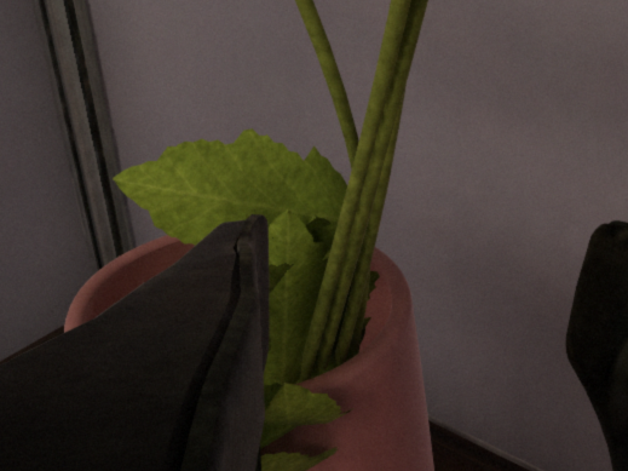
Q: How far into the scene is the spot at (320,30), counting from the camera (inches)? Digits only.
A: 6.2
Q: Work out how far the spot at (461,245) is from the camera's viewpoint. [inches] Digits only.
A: 21.0
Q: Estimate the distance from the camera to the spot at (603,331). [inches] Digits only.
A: 3.4
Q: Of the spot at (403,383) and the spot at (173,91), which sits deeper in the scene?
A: spot at (173,91)
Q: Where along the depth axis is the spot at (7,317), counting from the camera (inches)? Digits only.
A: 29.6
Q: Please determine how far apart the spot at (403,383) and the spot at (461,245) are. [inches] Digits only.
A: 12.9
